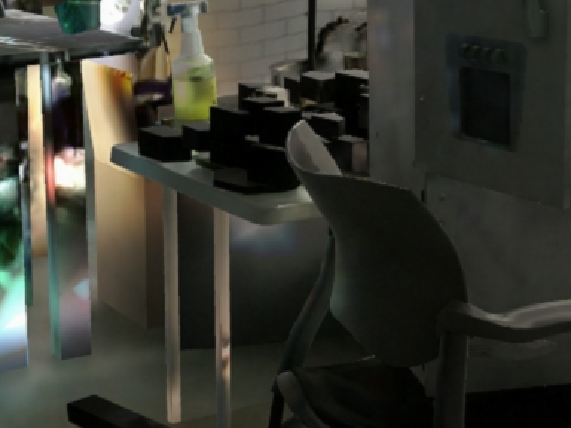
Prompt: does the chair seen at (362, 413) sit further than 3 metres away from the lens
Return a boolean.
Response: False

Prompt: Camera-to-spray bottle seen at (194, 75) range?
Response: 2.76 metres

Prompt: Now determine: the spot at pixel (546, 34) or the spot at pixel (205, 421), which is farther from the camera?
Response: The spot at pixel (205, 421)

